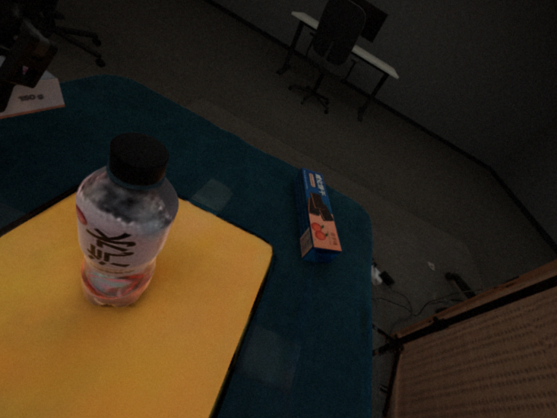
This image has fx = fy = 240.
So is point (210, 124) further from the camera than 100 cm, would you say? Reply YES or NO.
NO.
So is point (454, 338) further from the camera than 60 cm, would you say? Reply YES or NO.
YES.
So is point (137, 308) further from the camera than 65 cm, would you say? Reply YES or NO.
NO.
So is point (134, 397) further from the camera than 10 cm, would you say? Reply YES or NO.
YES.
